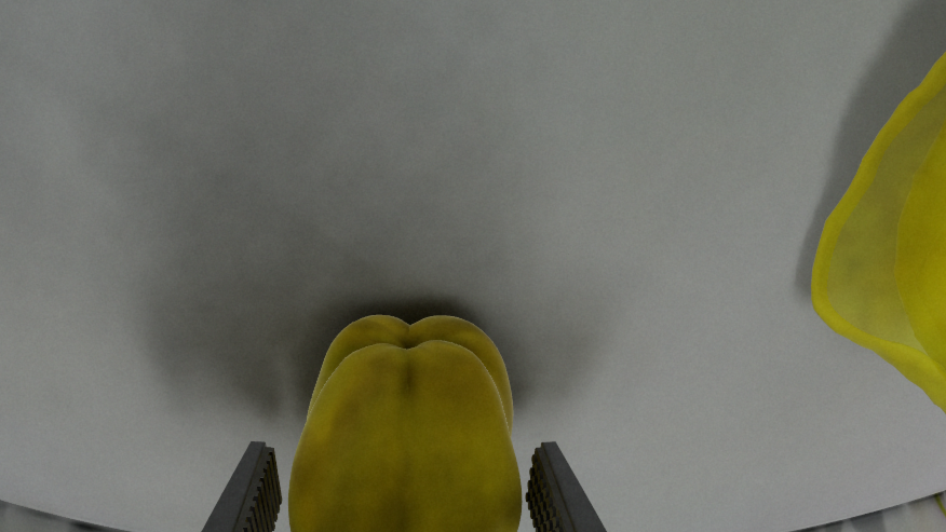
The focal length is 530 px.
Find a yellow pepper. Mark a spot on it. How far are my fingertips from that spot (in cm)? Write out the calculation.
Where the fingertips would meet: pixel (403, 455), depth ≈ 16.9 cm
Yellow pepper: pixel (416, 468), depth ≈ 12.2 cm
Ahead = object depth - fingertip depth = 12.2 - 16.9 = -4.7 cm
Right of the fingertips ≈ 0.3 cm
Down from the fingertips ≈ -1.0 cm
Distance = √(ahead² + right² + down²) = √((-4.7)² + 0.3² + (-1.0)²) = 4.8 cm
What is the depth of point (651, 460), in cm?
21.7
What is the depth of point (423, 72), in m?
0.118
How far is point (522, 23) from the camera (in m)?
0.110
